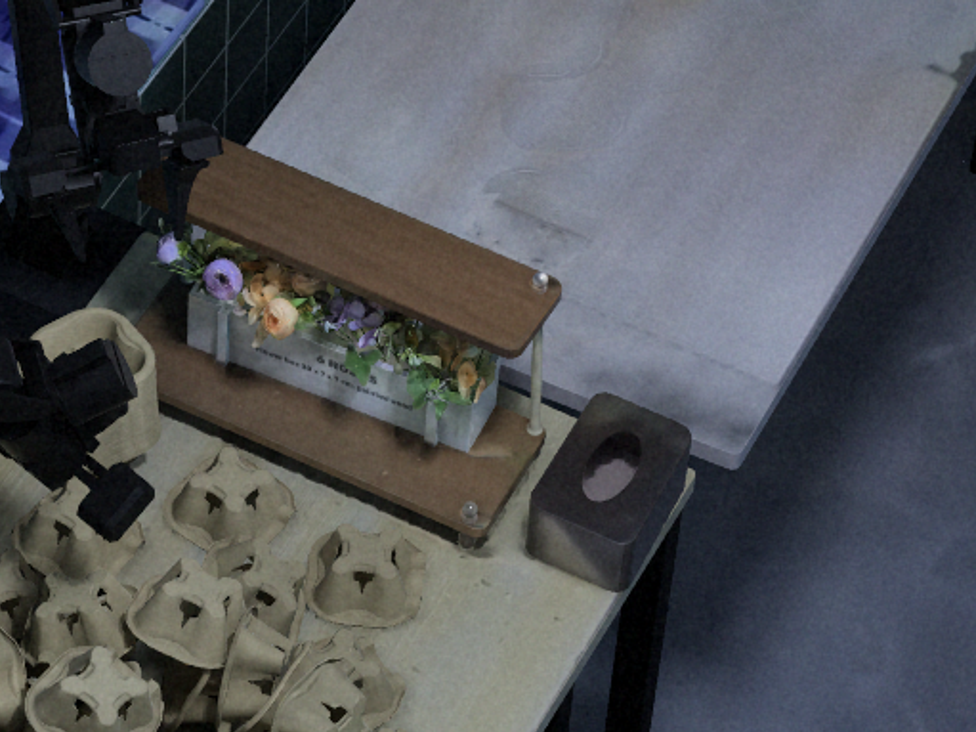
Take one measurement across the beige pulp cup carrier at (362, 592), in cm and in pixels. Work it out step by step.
Real span ~ 8.6 cm
Endpoints: (360, 626), (368, 533)
Span in pixels = sqrt((368 - 360)**2 + (626 - 533)**2) = 93 px
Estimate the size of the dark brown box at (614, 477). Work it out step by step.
Real span ~ 17.4 cm
Endpoints: (563, 570), (652, 411)
Span in pixels = sqrt((652 - 563)**2 + (570 - 411)**2) = 182 px
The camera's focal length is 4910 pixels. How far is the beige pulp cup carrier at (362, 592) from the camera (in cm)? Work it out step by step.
Depth = focal length * real span / span in pixels = 4910 * 8.6 / 93 = 454.0 cm
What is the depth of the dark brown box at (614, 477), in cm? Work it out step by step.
Depth = focal length * real span / span in pixels = 4910 * 17.4 / 182 = 469.4 cm
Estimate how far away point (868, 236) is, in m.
4.856
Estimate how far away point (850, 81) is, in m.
4.988
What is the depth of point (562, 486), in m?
4.539
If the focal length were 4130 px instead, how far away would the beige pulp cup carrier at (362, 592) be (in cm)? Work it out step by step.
Depth = focal length * real span / span in pixels = 4130 * 8.6 / 93 = 381.9 cm
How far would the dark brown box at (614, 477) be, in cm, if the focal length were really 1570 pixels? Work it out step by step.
Depth = focal length * real span / span in pixels = 1570 * 17.4 / 182 = 150.1 cm
